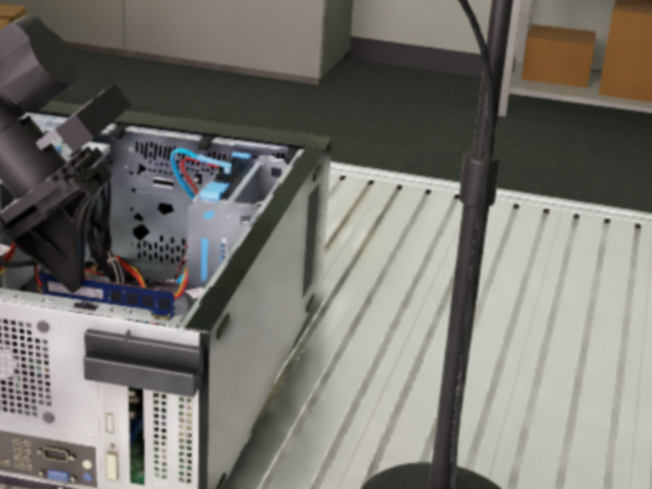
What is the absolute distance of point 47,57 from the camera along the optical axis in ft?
3.36

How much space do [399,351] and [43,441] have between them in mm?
403

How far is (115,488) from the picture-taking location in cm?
95.4

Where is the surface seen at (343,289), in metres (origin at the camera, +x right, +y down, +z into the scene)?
(0.020, 0.051, 1.328)

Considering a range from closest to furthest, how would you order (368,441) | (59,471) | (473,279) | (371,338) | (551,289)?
(473,279), (59,471), (368,441), (371,338), (551,289)

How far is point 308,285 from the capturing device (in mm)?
1243

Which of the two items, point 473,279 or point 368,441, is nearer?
point 473,279

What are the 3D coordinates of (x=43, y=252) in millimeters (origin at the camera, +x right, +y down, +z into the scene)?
(-264, 8, 1114)

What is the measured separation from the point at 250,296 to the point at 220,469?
14.5 centimetres

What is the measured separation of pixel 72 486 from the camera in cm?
96.0

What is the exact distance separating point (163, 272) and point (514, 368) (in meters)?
0.40

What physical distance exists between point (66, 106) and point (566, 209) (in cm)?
67.0

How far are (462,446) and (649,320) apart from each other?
35.0cm

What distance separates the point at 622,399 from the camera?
3.777ft

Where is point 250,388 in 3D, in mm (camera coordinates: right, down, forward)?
(-66, 126, 1039)

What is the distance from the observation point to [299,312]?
1218 millimetres

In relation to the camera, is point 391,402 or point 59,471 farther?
point 391,402

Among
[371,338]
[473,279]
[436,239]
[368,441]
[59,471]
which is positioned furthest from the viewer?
[436,239]

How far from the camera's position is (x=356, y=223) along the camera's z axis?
1.49m

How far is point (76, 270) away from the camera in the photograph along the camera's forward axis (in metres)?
1.12

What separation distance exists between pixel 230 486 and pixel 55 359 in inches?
7.42

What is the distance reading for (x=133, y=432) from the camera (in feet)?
3.29

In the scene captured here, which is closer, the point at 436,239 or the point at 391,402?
the point at 391,402
